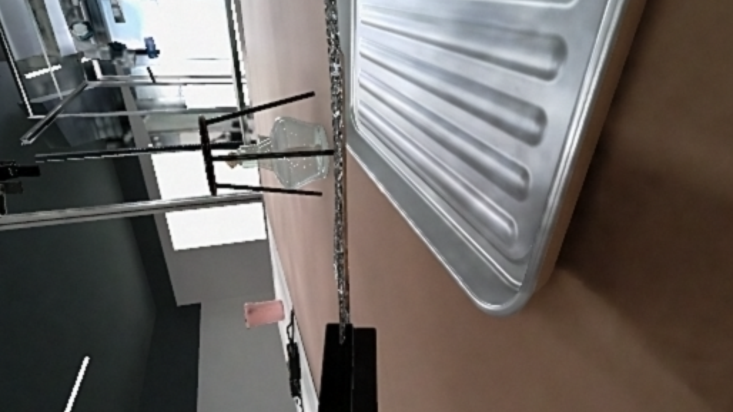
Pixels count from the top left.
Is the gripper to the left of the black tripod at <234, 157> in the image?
No
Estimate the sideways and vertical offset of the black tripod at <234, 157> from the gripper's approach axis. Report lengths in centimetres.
Go 11.6 centimetres to the left and 4.0 centimetres down.
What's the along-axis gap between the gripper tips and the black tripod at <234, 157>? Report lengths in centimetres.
30.4 centimetres along the approach axis.
